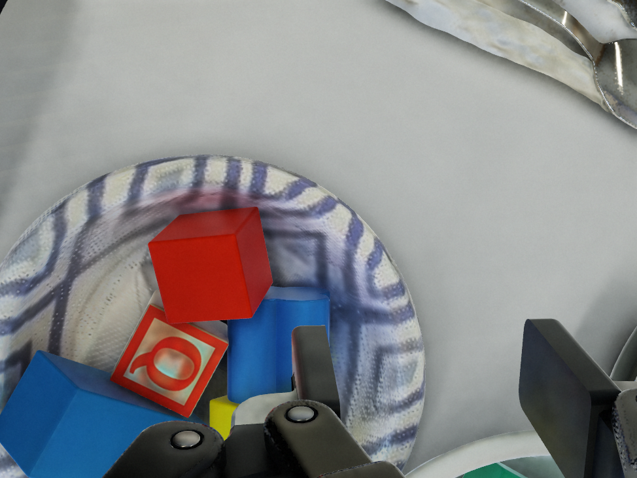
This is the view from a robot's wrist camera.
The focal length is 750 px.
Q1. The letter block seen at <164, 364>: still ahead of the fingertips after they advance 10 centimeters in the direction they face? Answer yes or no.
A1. no

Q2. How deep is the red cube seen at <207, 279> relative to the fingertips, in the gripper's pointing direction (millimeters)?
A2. approximately 72 millimeters

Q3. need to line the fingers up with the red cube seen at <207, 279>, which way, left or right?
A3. left

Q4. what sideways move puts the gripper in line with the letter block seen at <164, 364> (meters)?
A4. 0.070 meters left

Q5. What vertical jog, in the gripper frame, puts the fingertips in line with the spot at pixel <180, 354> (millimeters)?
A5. 36 millimeters down

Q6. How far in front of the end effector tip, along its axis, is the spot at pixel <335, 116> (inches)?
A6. approximately 5.0 inches

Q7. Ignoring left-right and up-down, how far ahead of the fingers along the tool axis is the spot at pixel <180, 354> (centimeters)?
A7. approximately 7.9 centimeters

